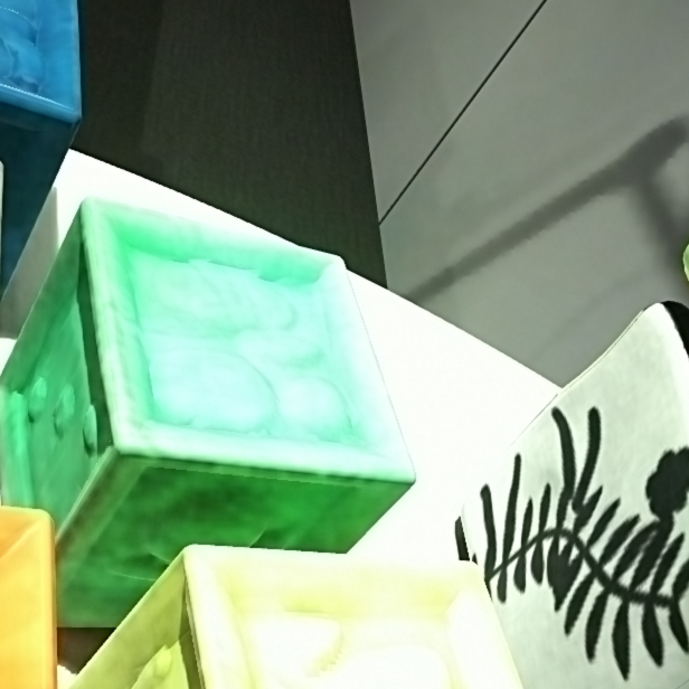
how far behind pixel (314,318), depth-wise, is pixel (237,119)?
approx. 161.0 cm
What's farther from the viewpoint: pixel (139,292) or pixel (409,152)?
pixel (409,152)
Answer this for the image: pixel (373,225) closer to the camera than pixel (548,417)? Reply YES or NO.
NO
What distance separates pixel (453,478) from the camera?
approx. 26.2 cm
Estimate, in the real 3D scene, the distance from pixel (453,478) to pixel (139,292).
approx. 11.9 cm
